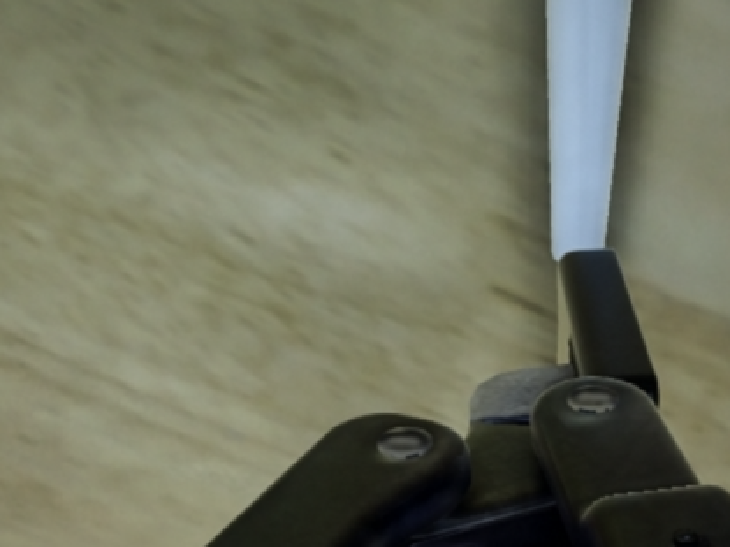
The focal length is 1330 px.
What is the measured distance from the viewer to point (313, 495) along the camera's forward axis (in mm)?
113

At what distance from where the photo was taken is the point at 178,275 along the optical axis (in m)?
0.229

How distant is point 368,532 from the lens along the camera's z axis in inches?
4.29

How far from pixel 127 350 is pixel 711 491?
0.150 m

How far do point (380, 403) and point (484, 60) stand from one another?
6.4 centimetres

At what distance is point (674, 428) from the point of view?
236 millimetres

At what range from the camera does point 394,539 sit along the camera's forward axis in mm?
112

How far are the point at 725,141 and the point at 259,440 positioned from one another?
0.097 meters

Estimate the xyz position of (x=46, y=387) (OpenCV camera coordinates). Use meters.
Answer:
(-0.056, 0.020, 0.238)

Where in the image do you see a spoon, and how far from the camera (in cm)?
(593, 58), 19.9 cm

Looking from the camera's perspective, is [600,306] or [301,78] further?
[301,78]

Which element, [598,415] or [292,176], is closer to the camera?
[598,415]

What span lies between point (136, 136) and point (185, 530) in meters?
0.076

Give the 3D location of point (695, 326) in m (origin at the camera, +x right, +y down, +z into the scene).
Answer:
(0.057, 0.009, 0.228)

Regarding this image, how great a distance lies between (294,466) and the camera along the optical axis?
0.386 ft

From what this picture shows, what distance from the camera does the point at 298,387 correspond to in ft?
0.775

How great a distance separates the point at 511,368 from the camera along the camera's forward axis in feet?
0.765

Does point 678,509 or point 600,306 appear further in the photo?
point 600,306
